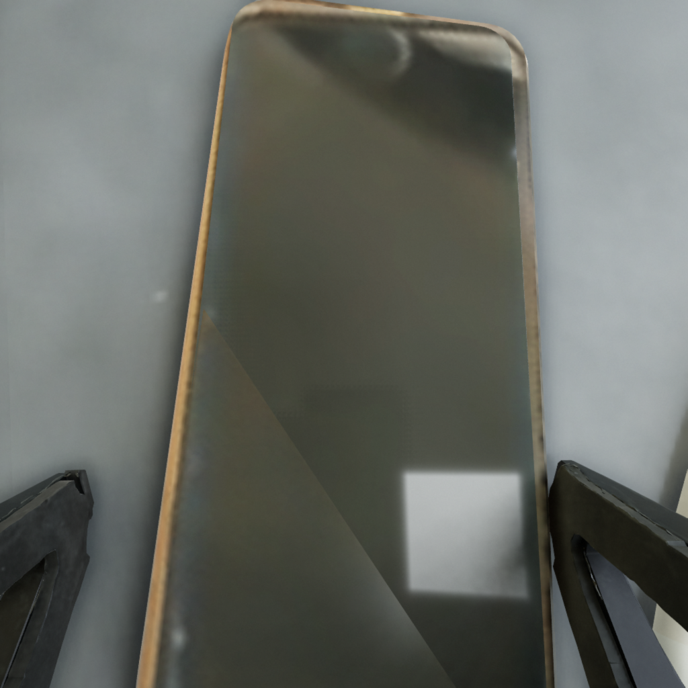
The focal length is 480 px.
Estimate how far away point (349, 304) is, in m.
0.098
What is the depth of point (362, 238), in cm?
10.1
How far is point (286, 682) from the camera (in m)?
0.084
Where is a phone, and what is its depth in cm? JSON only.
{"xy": [402, 552], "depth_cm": 8.9}
